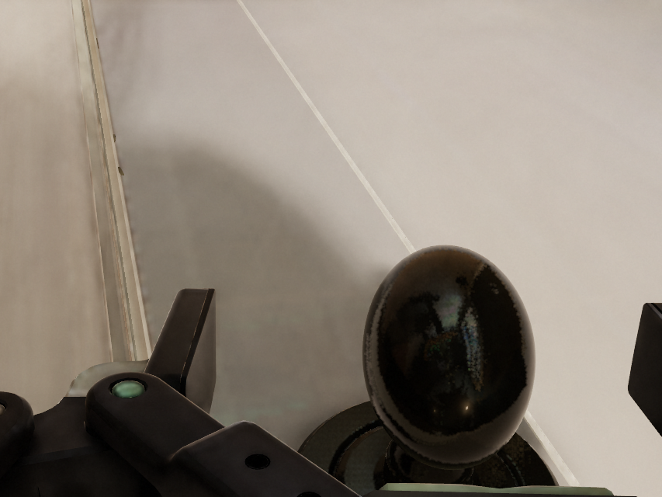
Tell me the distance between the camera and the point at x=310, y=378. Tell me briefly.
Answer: 22.8 centimeters or so.
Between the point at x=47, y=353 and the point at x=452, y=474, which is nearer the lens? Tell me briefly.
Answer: Closer: the point at x=452, y=474
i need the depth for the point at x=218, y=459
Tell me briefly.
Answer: The point at x=218, y=459 sits about 9.0 centimeters away.
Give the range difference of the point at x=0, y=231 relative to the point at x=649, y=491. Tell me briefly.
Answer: Estimated 5.1 centimeters.
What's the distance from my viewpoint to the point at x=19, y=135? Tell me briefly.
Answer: About 33.1 centimeters from the camera.
